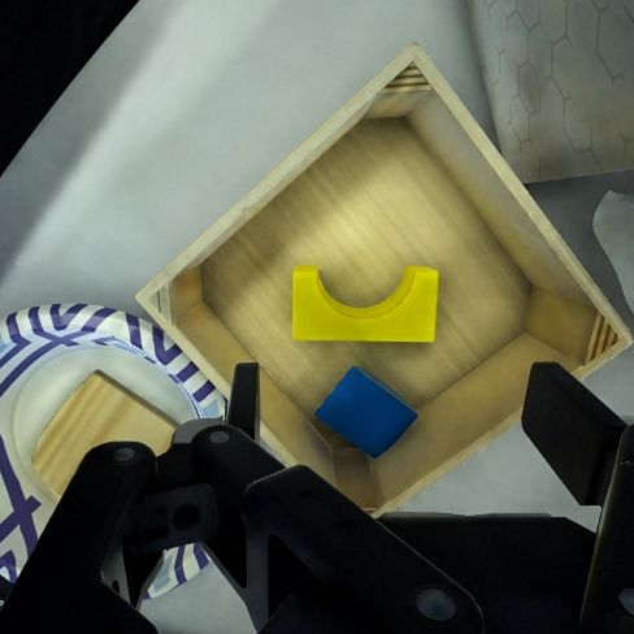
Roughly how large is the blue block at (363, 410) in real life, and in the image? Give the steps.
True span ≈ 3.8 cm
Opposite edges: (335, 387), (398, 438)
Span in the image = sqrt((398 - 335)^2 + (438 - 387)^2) = 81 px
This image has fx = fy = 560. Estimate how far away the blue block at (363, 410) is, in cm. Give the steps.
Distance = focal length * true span / span in the image = 560 * 3.8 / 81 = 26.3 cm
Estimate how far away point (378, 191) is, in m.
0.25
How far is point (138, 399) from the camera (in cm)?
28.1
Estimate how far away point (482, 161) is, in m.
0.20
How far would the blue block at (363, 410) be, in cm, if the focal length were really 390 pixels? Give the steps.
Distance = focal length * true span / span in the image = 390 * 3.8 / 81 = 18.3 cm
